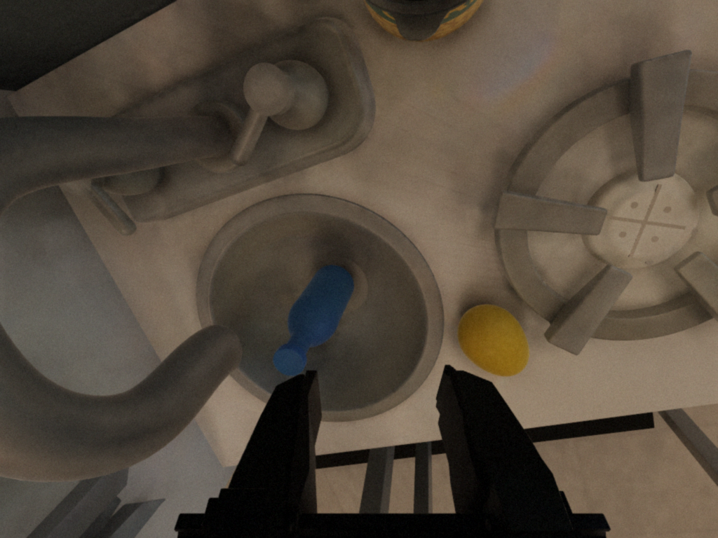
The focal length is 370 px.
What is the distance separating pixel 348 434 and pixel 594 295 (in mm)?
182

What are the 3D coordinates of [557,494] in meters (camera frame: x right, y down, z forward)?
(0.042, 0.048, 0.079)

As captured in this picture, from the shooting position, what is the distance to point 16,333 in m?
0.191

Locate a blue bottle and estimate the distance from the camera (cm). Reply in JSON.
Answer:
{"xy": [320, 301], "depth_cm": 22.8}

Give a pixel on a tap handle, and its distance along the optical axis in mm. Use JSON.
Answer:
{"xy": [278, 90], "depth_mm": 136}

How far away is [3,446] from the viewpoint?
2.78 inches

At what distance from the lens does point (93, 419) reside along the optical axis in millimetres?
84

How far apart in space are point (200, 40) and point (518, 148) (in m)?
0.168

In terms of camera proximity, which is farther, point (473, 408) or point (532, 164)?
point (532, 164)

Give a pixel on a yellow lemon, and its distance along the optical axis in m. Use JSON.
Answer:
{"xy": [491, 331], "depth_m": 0.186}

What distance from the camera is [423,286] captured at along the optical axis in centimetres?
21.3

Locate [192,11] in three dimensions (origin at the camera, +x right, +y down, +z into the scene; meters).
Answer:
(-0.082, -0.128, 0.184)

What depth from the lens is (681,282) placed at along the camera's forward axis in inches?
7.49

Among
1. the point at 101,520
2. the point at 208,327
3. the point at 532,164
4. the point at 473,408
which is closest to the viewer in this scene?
the point at 473,408

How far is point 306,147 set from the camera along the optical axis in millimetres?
185

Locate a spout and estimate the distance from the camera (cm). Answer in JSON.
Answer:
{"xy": [83, 443], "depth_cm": 8.1}

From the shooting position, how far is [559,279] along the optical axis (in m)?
0.200

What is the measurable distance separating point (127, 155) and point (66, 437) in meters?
0.083

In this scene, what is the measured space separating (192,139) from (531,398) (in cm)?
23.3

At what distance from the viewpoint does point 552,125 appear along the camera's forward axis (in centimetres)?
16.8
